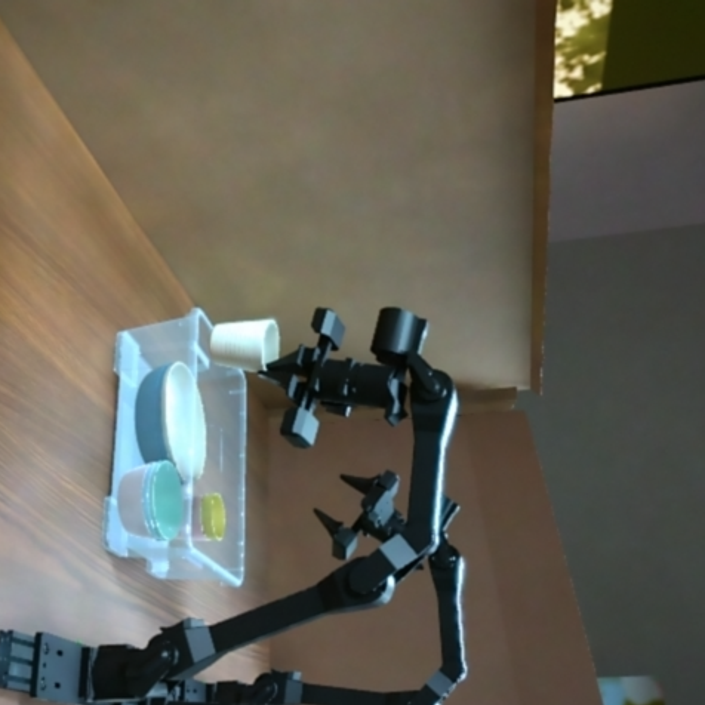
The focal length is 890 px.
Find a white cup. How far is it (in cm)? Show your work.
Pixel: (248, 338)
Endpoints: (208, 345), (278, 345)
Apparent size = 278 - 208 = 70 px
Physical size ~ 10.5 cm
Depth = focal length * physical size / apparent size = 890 * 10.5 / 70 = 133.5 cm
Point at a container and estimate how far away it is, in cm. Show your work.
Pixel: (166, 462)
Endpoints: (172, 578), (176, 320)
Apparent size = sqrt((176 - 172)**2 + (578 - 320)**2) = 258 px
Physical size ~ 40.8 cm
Depth = focal length * physical size / apparent size = 890 * 40.8 / 258 = 140.7 cm
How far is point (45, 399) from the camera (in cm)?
115.5
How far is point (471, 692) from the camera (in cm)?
201.1
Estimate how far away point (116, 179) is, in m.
1.429
